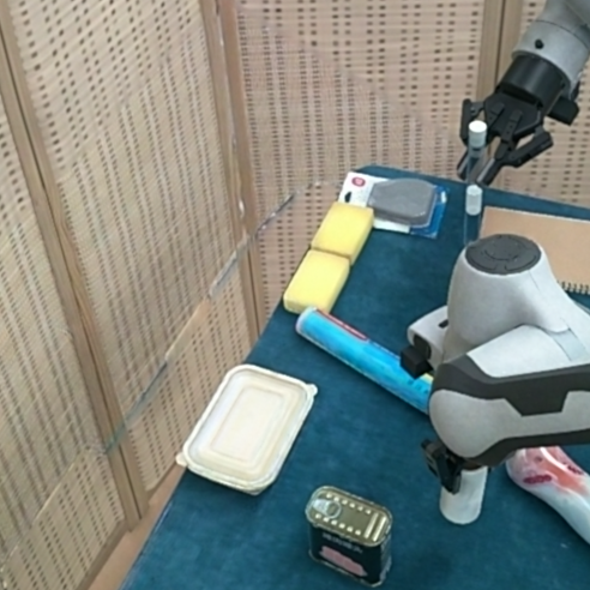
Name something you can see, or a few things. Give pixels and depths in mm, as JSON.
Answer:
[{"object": "clear tube", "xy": [473, 217], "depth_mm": 1466}, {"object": "yellow sponge", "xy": [350, 236], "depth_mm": 1707}, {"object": "blue food wrap roll", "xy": [386, 368], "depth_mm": 1514}]

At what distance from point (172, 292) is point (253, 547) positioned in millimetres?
801

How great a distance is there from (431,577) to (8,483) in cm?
77.3

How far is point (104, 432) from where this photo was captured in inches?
80.18

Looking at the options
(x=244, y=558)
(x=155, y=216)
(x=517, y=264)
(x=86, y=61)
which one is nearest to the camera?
(x=517, y=264)

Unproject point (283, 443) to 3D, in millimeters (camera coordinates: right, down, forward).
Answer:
(-15, 188, 1415)

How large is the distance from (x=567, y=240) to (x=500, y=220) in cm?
10.8

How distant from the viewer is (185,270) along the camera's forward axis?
2.10 meters

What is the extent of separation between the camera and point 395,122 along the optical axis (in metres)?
2.10

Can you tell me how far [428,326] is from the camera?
1157mm

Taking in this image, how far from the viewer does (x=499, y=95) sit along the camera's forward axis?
1.43 metres

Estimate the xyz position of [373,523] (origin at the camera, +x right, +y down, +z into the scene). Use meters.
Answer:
(0.090, 0.263, 1.291)

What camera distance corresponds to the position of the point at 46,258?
1715 millimetres

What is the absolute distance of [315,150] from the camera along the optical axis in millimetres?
2147

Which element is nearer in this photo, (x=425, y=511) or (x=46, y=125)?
(x=425, y=511)

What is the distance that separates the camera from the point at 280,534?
54.49 inches

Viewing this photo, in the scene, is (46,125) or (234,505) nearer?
(234,505)

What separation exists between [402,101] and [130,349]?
0.69 metres
